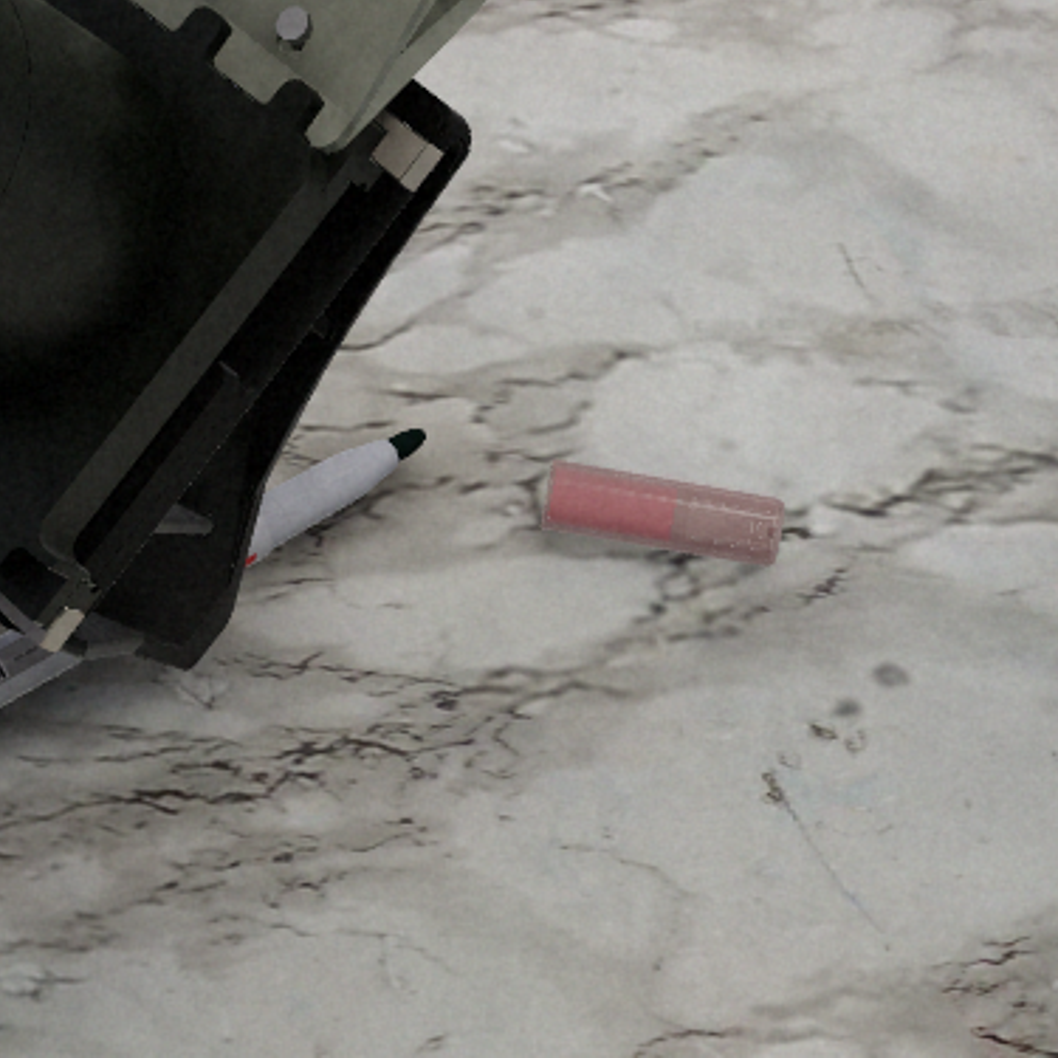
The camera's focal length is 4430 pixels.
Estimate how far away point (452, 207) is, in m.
0.836
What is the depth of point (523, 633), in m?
0.759
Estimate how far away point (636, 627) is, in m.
0.764
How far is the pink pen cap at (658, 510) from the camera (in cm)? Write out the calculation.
Real size ≈ 4.1 cm
Edge pixels: (547, 492), (780, 531)
Size in the image = √((780 − 547)² + (531 − 492)²) = 236 px
Distance = focal length × real size ÷ size in the image = 4430 × 4.1 ÷ 236 = 77.0 cm
